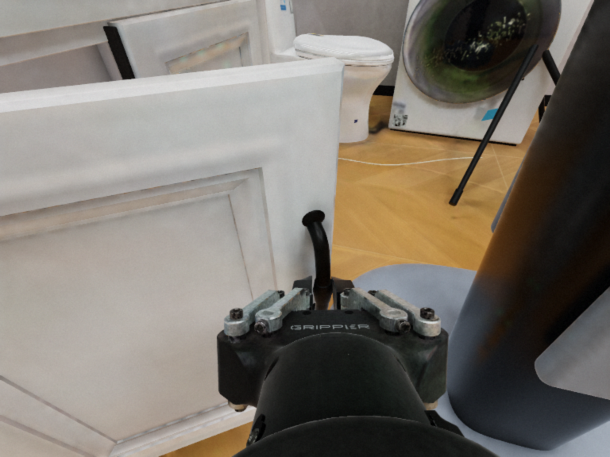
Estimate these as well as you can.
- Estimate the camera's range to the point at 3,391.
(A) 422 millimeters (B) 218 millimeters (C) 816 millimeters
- (B)
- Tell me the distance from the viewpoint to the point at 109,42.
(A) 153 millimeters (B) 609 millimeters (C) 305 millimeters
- (C)
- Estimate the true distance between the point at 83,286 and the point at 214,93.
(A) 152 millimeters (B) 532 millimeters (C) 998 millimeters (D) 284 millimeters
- (A)
